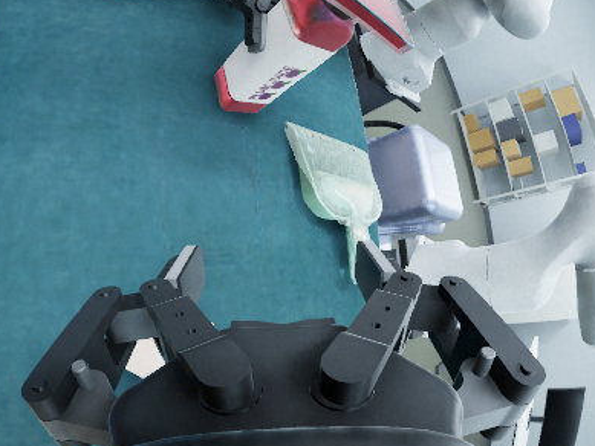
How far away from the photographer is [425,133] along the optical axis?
24.84 inches

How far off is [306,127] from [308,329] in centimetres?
36.7

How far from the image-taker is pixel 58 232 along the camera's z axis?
7.73 inches

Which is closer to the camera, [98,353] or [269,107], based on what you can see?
[98,353]

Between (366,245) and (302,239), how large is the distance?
22.6cm

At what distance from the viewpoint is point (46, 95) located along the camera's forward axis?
20.0cm

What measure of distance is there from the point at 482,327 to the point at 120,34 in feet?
1.273

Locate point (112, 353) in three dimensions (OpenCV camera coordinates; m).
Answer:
(-0.067, 0.047, 0.091)

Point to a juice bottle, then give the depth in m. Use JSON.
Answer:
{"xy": [240, 87], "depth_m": 0.292}

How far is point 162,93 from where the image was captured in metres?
0.282

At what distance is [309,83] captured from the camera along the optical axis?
442 millimetres

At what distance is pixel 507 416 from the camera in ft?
0.189

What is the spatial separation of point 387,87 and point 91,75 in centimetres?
55.8

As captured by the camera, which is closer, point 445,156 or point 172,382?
point 172,382

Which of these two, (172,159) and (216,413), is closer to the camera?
(216,413)

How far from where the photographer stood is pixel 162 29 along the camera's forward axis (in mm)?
293

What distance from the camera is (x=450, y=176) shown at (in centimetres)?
68.0

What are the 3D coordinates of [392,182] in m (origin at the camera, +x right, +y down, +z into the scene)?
(0.209, -0.090, 0.658)

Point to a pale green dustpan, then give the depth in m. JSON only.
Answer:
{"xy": [340, 191], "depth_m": 0.377}
